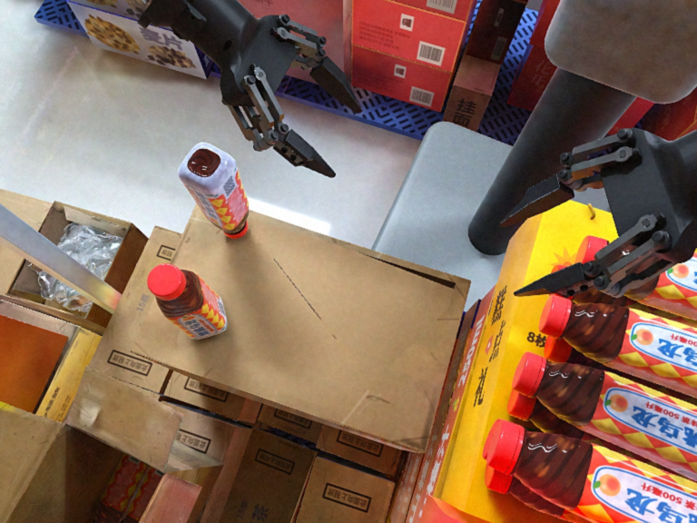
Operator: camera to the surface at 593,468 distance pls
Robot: 41.1 cm.
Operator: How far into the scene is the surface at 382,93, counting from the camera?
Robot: 191.1 cm.
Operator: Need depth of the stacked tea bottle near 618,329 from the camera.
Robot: 50.0 cm.
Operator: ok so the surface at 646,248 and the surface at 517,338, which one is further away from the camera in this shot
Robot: The surface at 517,338.
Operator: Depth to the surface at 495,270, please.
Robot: 147.6 cm.
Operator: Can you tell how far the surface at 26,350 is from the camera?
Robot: 105.5 cm.
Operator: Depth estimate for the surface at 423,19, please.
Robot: 153.4 cm.
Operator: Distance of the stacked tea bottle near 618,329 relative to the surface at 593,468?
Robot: 14.4 cm.
